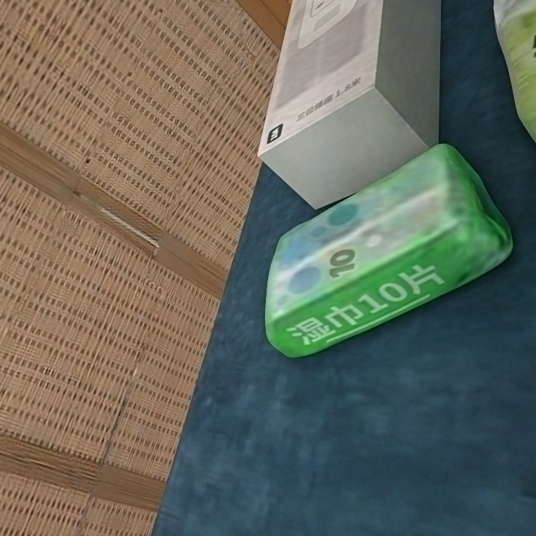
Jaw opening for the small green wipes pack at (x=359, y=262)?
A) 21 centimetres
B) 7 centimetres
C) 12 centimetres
B
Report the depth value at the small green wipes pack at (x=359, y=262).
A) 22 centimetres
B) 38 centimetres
A
